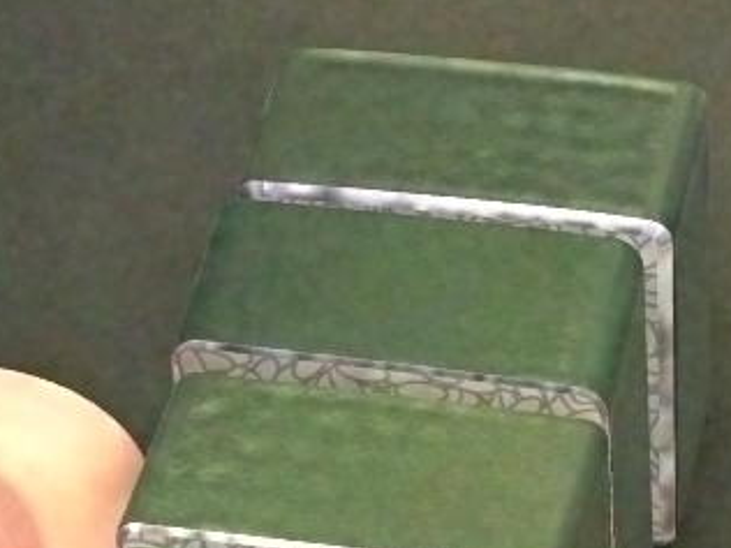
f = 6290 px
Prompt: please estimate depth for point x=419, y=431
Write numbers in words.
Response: Five hundred sixteen millimetres

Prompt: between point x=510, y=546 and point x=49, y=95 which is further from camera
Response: Point x=49, y=95

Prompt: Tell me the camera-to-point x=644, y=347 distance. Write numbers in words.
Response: Five hundred forty-one millimetres

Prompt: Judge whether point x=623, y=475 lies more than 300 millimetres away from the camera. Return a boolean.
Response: True

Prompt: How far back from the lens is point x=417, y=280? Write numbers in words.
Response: Five hundred thirty-one millimetres

